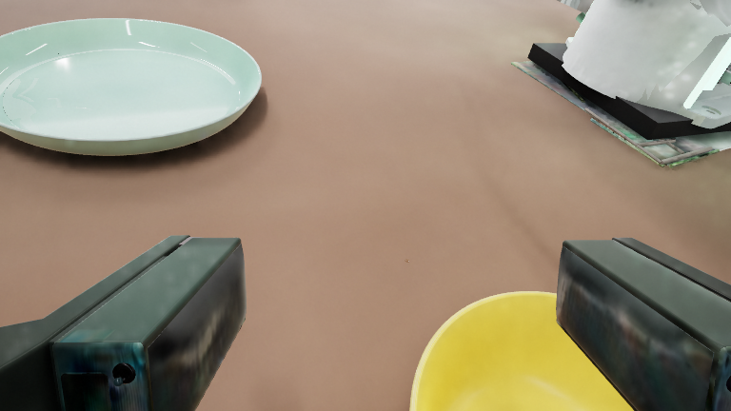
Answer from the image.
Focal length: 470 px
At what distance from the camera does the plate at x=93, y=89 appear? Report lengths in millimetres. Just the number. 329
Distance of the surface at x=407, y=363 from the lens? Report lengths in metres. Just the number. 0.206
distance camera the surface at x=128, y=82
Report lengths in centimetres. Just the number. 34.5
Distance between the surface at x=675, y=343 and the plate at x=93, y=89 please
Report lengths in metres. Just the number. 0.367
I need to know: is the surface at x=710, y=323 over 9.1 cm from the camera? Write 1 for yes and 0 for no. 0
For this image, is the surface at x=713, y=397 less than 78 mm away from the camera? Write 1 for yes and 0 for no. 1
